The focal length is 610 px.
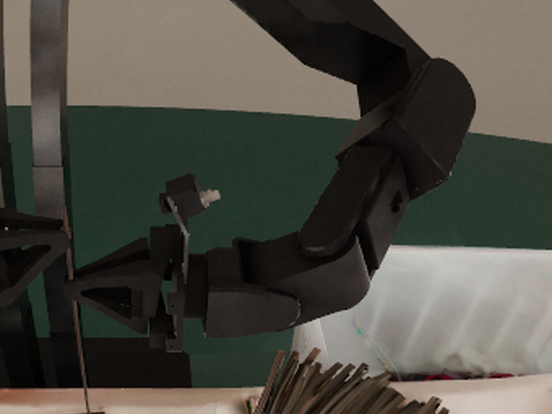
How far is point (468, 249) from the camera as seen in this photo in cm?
122.5

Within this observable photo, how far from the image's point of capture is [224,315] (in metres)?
0.50

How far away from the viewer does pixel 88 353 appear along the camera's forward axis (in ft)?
4.70

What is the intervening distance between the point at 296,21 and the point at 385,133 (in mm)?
154

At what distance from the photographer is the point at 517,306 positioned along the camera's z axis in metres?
1.30

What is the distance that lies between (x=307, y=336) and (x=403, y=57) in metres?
0.49

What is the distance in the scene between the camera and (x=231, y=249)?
521 mm

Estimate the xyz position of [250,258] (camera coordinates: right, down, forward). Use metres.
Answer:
(-0.022, 0.045, 0.536)

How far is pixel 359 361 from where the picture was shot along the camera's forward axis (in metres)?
1.33

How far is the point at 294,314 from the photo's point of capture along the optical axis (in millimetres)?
511

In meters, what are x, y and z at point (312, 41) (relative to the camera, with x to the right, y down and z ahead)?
(0.037, -0.179, 0.649)

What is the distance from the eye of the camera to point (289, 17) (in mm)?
622

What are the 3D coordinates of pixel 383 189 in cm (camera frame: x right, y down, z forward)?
(9.8, -1.7, 55.6)

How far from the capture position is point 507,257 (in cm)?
122.6
